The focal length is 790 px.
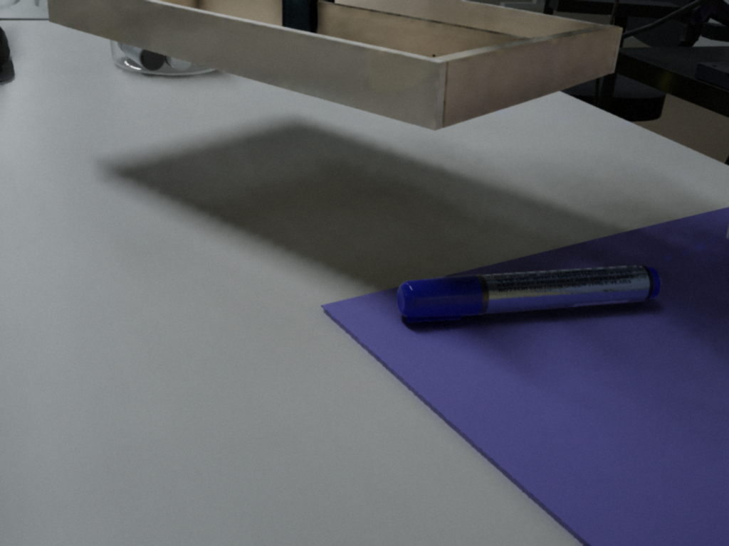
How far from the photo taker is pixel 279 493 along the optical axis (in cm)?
25.6

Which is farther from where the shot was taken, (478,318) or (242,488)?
(478,318)

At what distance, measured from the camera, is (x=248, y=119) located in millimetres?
627

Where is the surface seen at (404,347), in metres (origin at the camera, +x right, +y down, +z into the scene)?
(0.017, 0.032, 0.336)

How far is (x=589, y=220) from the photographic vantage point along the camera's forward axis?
0.486 m

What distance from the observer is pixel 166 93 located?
26.67 inches

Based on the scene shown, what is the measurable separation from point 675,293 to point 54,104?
483mm

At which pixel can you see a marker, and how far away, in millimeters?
[594, 284], 367 millimeters

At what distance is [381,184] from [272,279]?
15.3cm

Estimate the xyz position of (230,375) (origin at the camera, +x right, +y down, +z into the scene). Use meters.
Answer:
(-0.053, 0.041, 0.313)

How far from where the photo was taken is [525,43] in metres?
0.359

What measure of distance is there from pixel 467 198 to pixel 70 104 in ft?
1.099

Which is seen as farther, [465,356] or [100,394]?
[465,356]

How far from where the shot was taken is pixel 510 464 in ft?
0.897

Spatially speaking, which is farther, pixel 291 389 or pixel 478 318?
pixel 478 318

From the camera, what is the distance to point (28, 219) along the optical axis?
430mm

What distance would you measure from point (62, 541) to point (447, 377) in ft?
0.504

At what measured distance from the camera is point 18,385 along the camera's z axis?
0.977 feet
